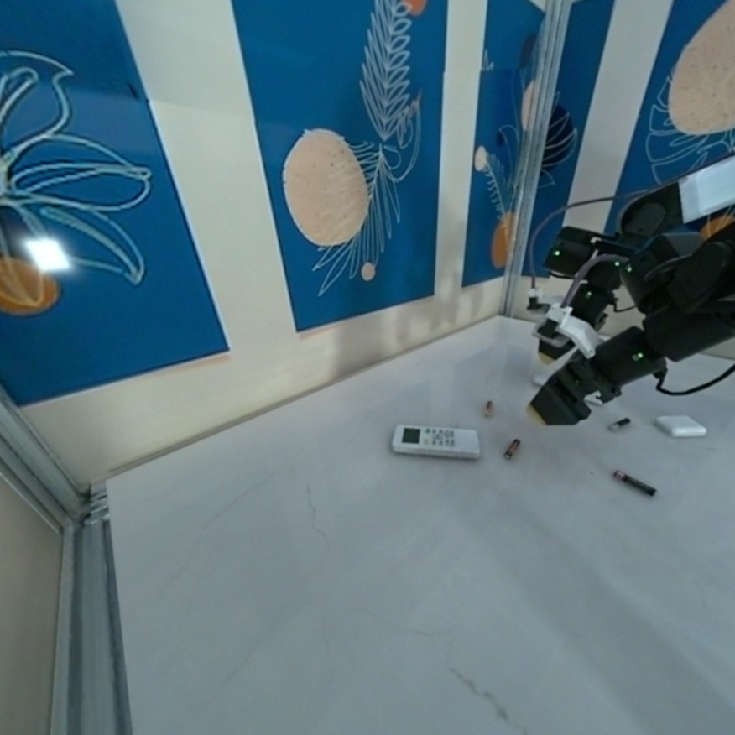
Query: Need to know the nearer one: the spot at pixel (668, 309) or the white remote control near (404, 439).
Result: the spot at pixel (668, 309)
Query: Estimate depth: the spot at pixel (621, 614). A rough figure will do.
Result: about 22 centimetres
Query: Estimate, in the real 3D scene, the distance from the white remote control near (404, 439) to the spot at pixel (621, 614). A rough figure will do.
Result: about 29 centimetres
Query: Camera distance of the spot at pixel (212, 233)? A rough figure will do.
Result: about 47 centimetres
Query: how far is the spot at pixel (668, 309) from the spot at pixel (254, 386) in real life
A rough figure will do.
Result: about 60 centimetres
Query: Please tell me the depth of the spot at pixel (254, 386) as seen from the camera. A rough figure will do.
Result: about 57 centimetres
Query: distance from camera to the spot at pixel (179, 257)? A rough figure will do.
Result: about 45 centimetres
